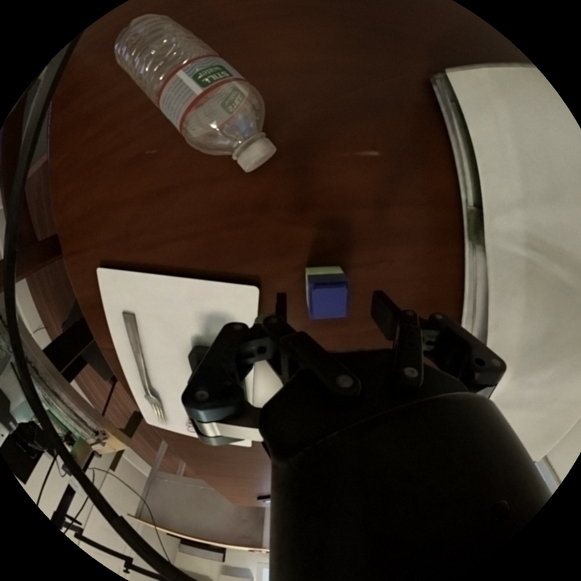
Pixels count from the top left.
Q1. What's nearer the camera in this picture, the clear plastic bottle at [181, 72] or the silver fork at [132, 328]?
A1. clear plastic bottle

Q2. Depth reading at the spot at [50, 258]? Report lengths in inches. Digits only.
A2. 7.6

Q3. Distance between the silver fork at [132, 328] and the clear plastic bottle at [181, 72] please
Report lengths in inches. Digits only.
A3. 10.3

